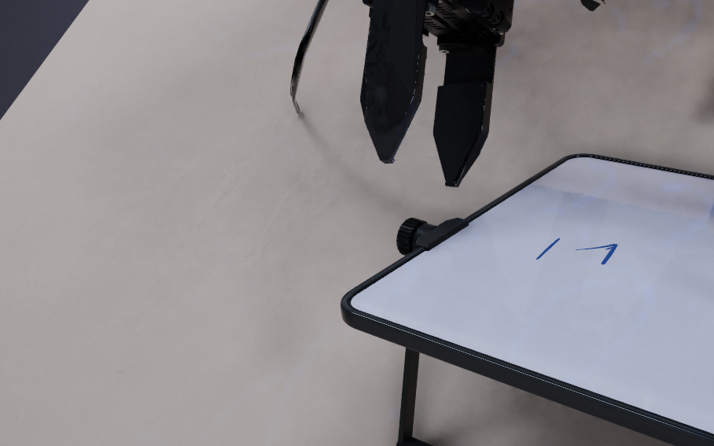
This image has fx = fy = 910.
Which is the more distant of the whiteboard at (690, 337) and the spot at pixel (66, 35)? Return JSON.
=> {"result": "spot at pixel (66, 35)"}
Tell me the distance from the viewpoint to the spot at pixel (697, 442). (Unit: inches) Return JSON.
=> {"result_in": 10.6}
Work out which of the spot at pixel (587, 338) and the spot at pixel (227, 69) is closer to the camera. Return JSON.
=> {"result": "spot at pixel (587, 338)"}
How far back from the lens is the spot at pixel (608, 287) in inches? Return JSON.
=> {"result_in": 14.1}
